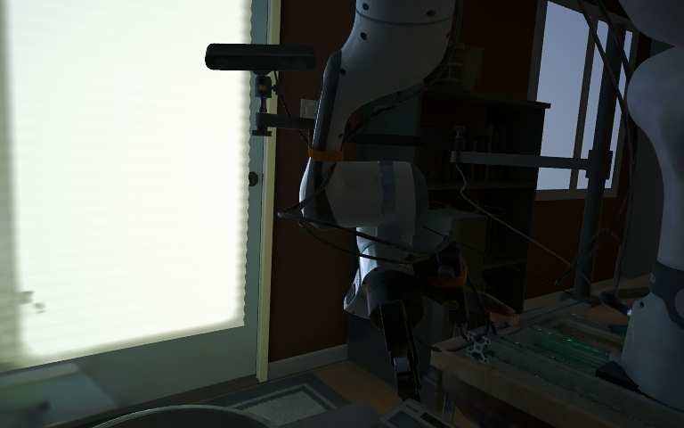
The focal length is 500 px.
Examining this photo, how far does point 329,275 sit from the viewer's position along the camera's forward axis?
7.650 feet

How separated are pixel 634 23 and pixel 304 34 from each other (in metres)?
1.715

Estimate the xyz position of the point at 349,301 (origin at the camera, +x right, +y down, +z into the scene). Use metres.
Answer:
(0.011, 0.130, 0.735)

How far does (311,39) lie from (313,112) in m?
0.300

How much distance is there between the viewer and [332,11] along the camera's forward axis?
83.43 inches

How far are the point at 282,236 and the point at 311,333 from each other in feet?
1.644

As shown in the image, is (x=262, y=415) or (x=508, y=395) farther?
(x=262, y=415)

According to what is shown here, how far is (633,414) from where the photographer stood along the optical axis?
0.554 m

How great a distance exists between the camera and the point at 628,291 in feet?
2.555

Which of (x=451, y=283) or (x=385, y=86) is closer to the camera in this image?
(x=385, y=86)

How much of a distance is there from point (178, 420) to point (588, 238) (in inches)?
32.58

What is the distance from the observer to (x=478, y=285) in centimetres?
206.8

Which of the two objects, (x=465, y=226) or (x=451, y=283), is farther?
(x=465, y=226)

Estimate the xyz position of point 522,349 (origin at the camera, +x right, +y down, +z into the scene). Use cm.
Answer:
(23.9, 17.9, 65.8)

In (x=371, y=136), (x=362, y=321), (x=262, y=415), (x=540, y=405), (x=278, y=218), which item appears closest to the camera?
(x=540, y=405)

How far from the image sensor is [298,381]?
2.202 metres

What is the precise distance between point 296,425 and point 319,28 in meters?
1.842

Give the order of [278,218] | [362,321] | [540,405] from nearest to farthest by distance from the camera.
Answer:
[540,405] < [278,218] < [362,321]

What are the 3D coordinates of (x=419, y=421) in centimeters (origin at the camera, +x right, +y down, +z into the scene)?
(8.5, 22.5, 54.0)

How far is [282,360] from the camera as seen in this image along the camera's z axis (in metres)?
2.237

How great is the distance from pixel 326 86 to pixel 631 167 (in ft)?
1.370

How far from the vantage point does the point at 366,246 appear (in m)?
0.725

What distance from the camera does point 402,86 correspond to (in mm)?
577
